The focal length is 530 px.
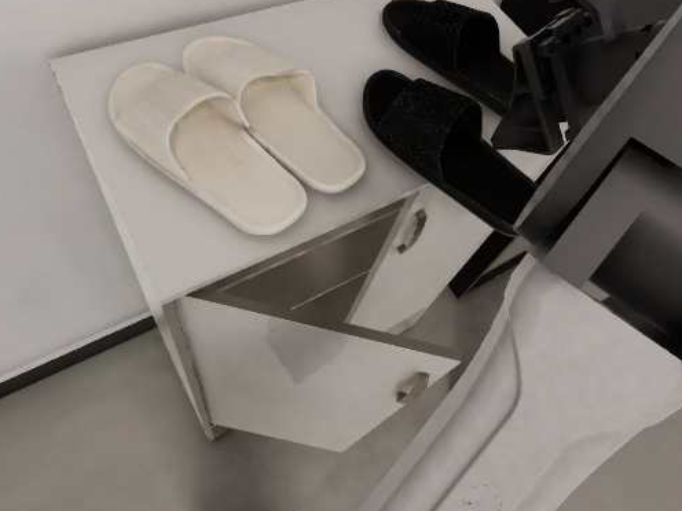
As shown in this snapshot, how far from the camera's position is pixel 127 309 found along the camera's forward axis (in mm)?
1212

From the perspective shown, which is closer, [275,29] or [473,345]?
[275,29]

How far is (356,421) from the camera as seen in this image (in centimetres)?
83.0

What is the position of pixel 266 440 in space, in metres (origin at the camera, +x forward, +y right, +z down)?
(1.278, -0.175, 0.432)

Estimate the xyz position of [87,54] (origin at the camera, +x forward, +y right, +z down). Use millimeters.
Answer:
(590, -286, -228)

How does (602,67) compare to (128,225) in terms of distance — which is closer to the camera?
(602,67)

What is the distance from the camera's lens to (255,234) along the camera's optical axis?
0.513m

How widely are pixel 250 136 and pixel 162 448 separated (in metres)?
0.924

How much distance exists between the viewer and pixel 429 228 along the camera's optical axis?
29.15 inches

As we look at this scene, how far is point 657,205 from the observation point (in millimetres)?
162

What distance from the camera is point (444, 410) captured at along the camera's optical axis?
21.7 centimetres

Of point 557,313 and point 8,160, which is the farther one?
point 8,160

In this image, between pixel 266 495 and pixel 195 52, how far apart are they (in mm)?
996

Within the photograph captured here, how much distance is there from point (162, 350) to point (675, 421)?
138.9 cm

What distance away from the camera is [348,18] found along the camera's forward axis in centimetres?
68.5

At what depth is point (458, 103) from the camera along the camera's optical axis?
56.1 cm

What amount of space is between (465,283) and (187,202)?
3.467 ft
